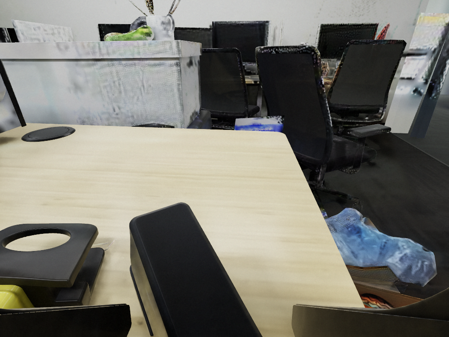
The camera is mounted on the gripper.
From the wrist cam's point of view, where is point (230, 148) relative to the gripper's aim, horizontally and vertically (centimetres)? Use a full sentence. To face point (230, 148) head-on, the hand should translate 1.7 centimeters right and 3.1 centimeters up.
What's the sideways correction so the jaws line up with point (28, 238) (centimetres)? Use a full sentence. Taken left-right from the claw, point (28, 238) is located 16.7 centimeters left.
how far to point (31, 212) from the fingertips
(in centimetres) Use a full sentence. Distance from the claw tips to point (31, 212) is estimated at 23.4 centimeters.
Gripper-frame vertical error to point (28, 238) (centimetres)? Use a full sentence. The up/down move of the end effector in its own frame that lines it up with point (28, 238) is 1.9 centimeters down.
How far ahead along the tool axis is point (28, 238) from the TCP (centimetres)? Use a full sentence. For the fingertips to be even with point (28, 238), the arm must advance 9.8 centimeters.
